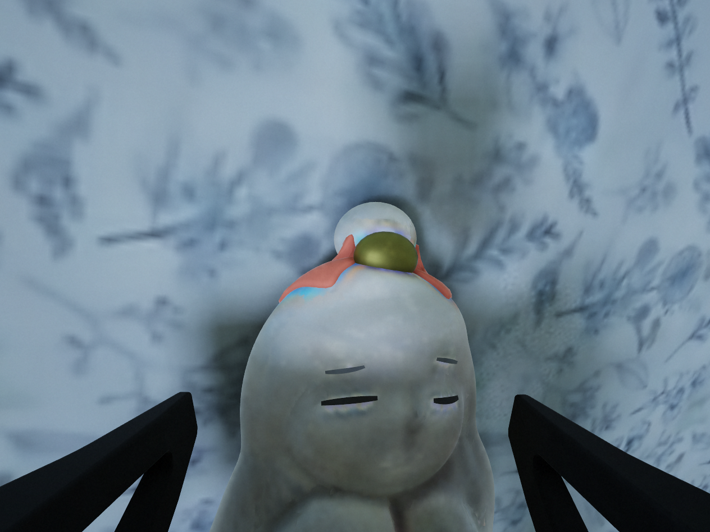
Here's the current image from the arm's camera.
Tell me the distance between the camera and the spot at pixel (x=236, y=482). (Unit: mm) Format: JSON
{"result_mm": 107}
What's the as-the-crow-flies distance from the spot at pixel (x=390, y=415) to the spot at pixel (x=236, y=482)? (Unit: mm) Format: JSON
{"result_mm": 50}
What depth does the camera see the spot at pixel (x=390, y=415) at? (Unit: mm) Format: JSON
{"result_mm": 89}
